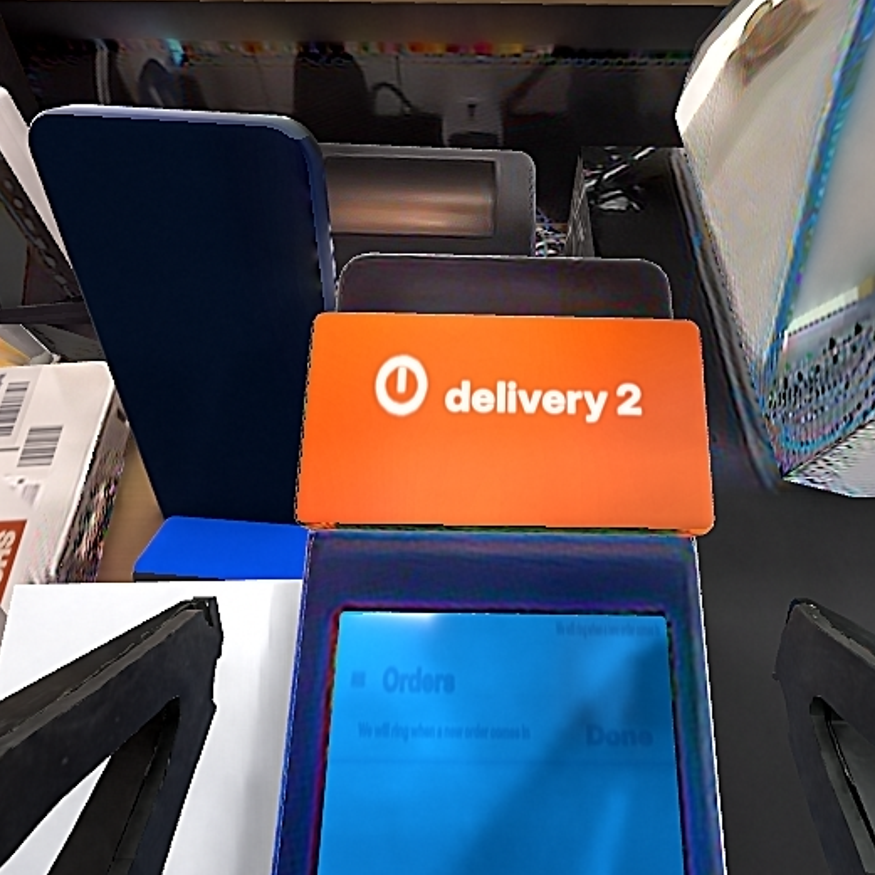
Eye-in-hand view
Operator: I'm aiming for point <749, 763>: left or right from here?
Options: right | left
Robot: right
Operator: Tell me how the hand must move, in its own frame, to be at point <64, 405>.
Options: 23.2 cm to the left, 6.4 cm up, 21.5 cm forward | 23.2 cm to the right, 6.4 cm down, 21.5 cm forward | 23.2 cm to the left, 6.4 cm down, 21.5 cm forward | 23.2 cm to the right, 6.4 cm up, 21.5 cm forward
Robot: 23.2 cm to the left, 6.4 cm down, 21.5 cm forward
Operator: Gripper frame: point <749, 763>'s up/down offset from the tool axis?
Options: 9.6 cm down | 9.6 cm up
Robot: 9.6 cm down
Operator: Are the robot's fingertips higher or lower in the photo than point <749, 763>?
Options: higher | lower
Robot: higher
